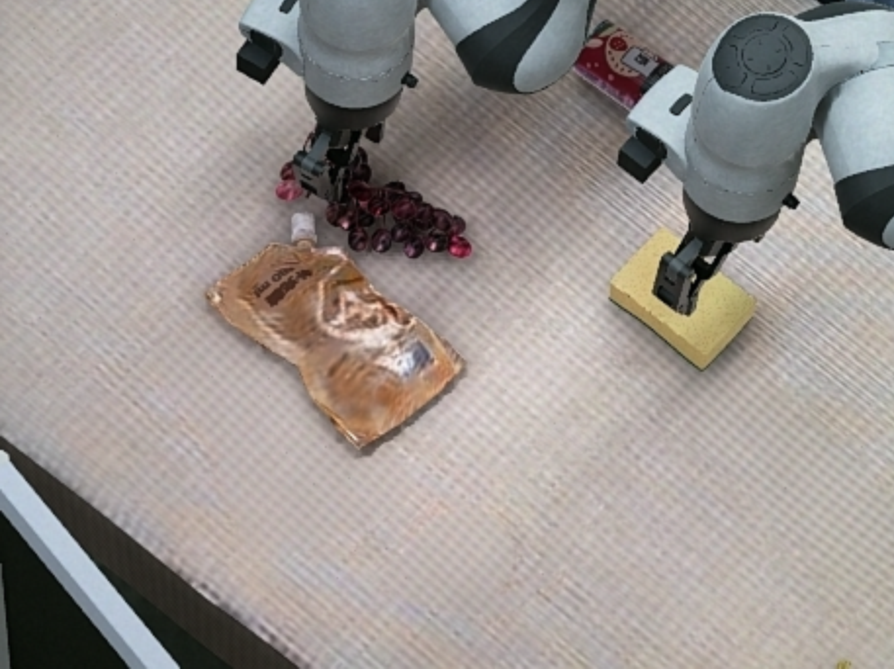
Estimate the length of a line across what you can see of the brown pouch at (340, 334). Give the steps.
Actual size ≈ 18.3 cm
Edges: (258, 254), (417, 408)
Size in pixels = sqrt((417 - 258)^2 + (408 - 254)^2) = 221 px
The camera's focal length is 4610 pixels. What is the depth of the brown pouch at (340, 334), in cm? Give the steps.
Depth = focal length * actual size / size in pixels = 4610 * 18.3 / 221 = 381.7 cm
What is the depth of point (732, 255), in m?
3.67
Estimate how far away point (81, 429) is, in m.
3.56
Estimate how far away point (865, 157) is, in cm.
327.0
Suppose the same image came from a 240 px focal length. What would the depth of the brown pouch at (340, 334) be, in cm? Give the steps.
Depth = focal length * actual size / size in pixels = 240 * 18.3 / 221 = 19.9 cm
